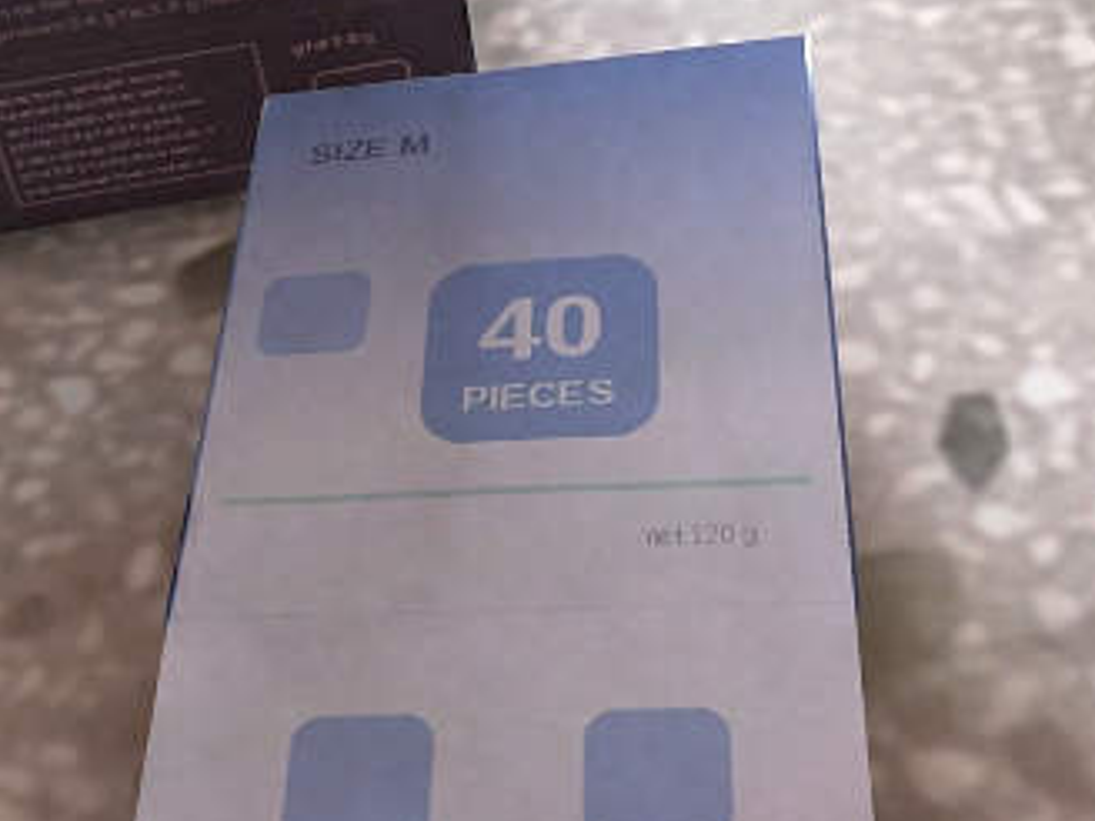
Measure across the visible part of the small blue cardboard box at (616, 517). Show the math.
Real size: about 11.3 cm
Endpoints: (183, 517), (850, 517)
Size in the image = 850 - 183 = 667 px
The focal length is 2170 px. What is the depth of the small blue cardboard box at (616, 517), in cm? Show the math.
Depth = focal length * real size / size in the image = 2170 * 11.3 / 667 = 36.8 cm
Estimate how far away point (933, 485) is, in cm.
43.7
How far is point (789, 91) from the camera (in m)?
0.427
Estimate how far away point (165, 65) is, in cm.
48.5
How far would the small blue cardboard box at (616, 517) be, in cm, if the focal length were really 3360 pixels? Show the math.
Depth = focal length * real size / size in the image = 3360 * 11.3 / 667 = 56.9 cm
